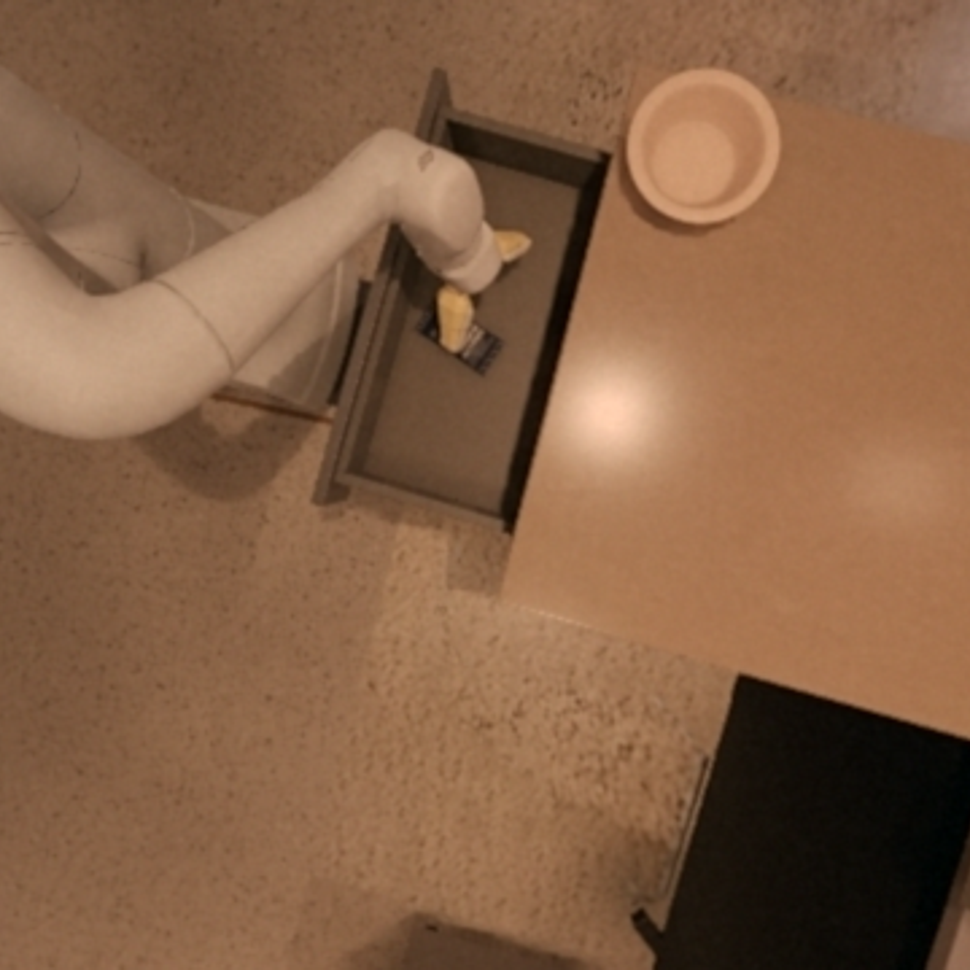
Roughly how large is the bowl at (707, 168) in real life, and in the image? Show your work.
Real size: about 15.9 cm
Opposite edges: (703, 70), (703, 223)
Size in the image = 223 - 70 = 153 px
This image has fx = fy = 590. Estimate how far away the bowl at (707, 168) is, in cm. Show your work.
Distance = focal length * real size / size in the image = 590 * 15.9 / 153 = 61.3 cm
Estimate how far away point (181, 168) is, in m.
1.580
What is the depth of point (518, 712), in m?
1.610
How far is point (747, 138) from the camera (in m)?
0.647
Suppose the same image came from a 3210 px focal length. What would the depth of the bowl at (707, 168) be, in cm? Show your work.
Distance = focal length * real size / size in the image = 3210 * 15.9 / 153 = 333.6 cm
